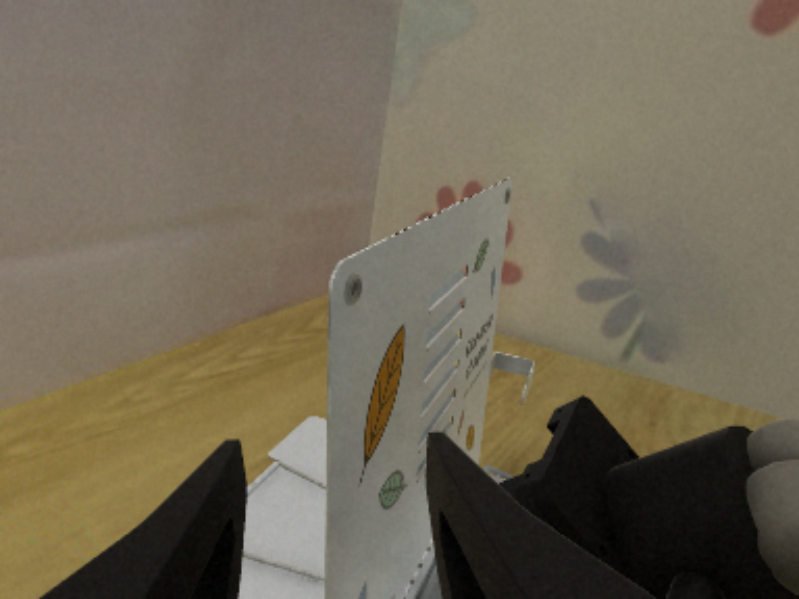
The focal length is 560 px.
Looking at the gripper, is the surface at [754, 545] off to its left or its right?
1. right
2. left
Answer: 1. right
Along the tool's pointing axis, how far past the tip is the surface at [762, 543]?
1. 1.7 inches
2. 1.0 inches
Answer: 2. 1.0 inches
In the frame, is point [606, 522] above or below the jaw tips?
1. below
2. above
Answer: 1. below
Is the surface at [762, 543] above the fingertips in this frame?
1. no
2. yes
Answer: 1. no
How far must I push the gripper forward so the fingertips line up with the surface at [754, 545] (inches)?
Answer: 1.0 inches.
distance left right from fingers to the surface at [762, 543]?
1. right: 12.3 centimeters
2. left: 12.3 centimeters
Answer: 1. right: 12.3 centimeters
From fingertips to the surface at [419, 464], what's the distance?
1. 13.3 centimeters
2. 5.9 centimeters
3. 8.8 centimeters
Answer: 1. 13.3 centimeters
